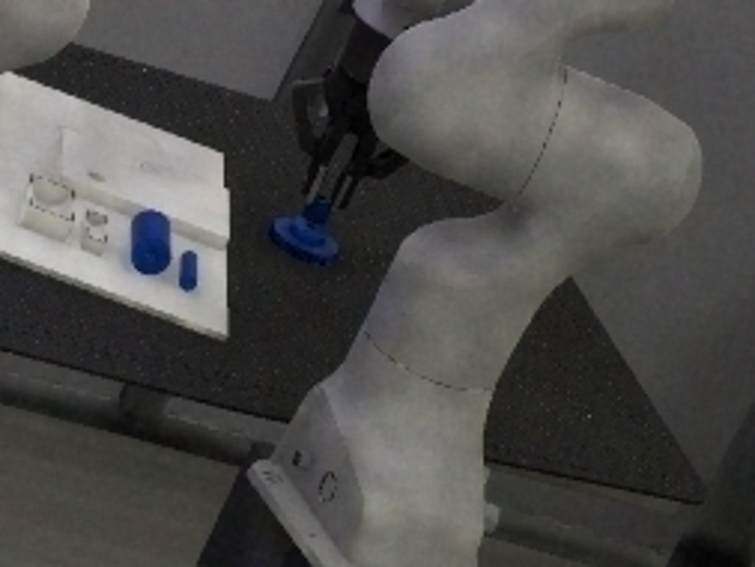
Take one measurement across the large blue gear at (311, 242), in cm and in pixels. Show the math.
True span ≈ 6.2 cm
Edges: (271, 223), (337, 255)
Span in the image = √((337 − 271)² + (255 − 223)²) = 73 px
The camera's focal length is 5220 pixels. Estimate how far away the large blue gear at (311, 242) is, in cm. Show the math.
Depth = focal length × true span / span in the image = 5220 × 6.2 / 73 = 443.3 cm
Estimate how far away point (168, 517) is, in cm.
567.9
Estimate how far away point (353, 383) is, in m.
3.930
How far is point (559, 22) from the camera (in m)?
3.803
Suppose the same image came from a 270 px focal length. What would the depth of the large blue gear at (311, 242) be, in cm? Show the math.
Depth = focal length × true span / span in the image = 270 × 6.2 / 73 = 22.9 cm
